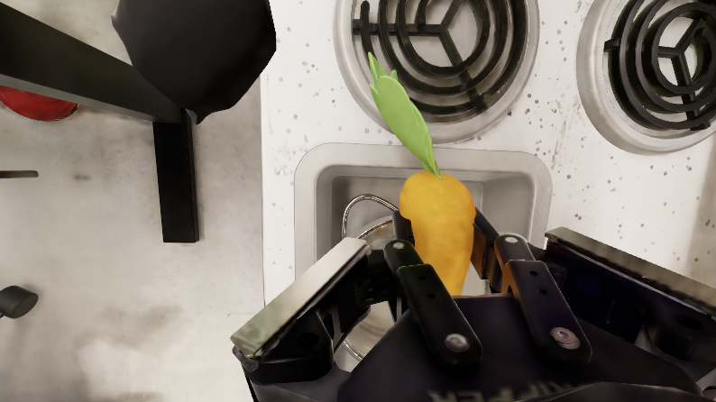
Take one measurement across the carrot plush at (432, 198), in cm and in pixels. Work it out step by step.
Real size ≈ 10.6 cm
Edges: (369, 65), (467, 272)
Size in pixels = sqrt((467 - 369)^2 + (272 - 65)^2) = 229 px
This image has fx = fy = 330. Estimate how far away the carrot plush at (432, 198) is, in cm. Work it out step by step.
Depth = focal length * real size / size in pixels = 330 * 10.6 / 229 = 15.3 cm
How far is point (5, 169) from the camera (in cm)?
69.8
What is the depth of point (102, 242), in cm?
74.7
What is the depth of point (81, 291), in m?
0.763
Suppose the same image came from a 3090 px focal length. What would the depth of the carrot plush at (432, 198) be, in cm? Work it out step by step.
Depth = focal length * real size / size in pixels = 3090 * 10.6 / 229 = 143.0 cm
